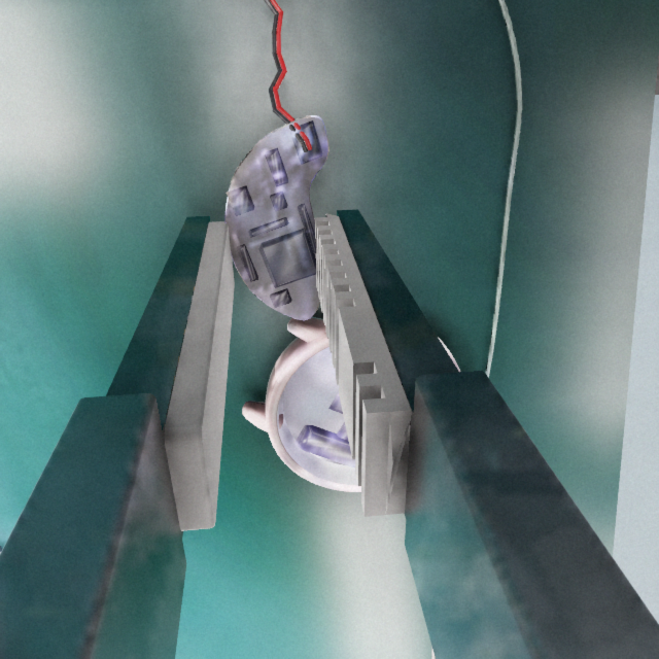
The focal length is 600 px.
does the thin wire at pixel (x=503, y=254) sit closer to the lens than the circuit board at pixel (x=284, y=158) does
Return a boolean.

False

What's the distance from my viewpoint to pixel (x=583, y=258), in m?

Around 0.126 meters.

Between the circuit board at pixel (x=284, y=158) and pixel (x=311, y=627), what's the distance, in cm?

Around 13.9 centimeters.

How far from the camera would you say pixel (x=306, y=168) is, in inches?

Around 3.6 inches.

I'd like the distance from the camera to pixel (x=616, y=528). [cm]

Around 128.0 centimeters.

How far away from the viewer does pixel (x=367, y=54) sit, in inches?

Around 4.1 inches.

